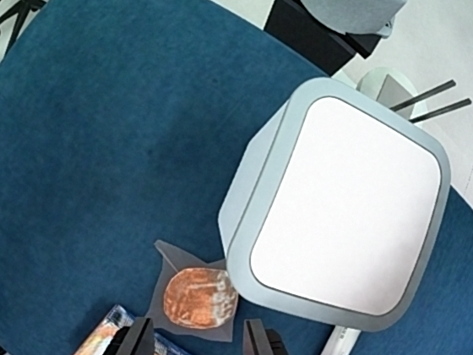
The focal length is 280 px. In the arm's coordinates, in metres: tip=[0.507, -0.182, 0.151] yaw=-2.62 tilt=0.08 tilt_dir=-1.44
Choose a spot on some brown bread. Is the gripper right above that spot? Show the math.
Brown bread: pixel (209, 299)
Where the gripper would land: (200, 247)
Offset right in the picture ~ 0.009 m
Offset up in the picture ~ -0.054 m
Picture right, in the arm's axes = (cos(yaw), sin(yaw)) = (cos(-2.62), sin(-2.62)) = (-0.867, -0.498)
Picture up, in the arm's axes = (-sin(yaw), cos(yaw)) = (0.498, -0.867)
Move = offset right * picture right + offset up * picture up = 0.009 * (-0.867, -0.498) + (-0.054) * (0.498, -0.867) = (-0.035, 0.042) m
Target = tip + move = (0.507, -0.182) + (-0.035, 0.042) = (0.472, -0.140) m
Length of the move = sqrt((-0.035)**2 + 0.042**2) = 0.055 m
Lined up (within 0.02 m)? 0.055 >= 0.02, so no
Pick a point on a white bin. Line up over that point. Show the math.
White bin: pixel (307, 196)
Where the gripper would land: (200, 247)
Offset right in the picture ~ 0.060 m
Offset up in the picture ~ 0.064 m
Picture right, in the arm's axes = (cos(yaw), sin(yaw)) = (cos(-2.62), sin(-2.62)) = (-0.867, -0.498)
Picture up, in the arm's axes = (-sin(yaw), cos(yaw)) = (0.498, -0.867)
Move = offset right * picture right + offset up * picture up = 0.060 * (-0.867, -0.498) + 0.064 * (0.498, -0.867) = (-0.020, -0.085) m
Target = tip + move = (0.507, -0.182) + (-0.020, -0.085) = (0.487, -0.267) m
Length of the move = sqrt((-0.020)**2 + (-0.085)**2) = 0.087 m
Lined up before moving (within 0.02 m)? 0.087 >= 0.02, so no
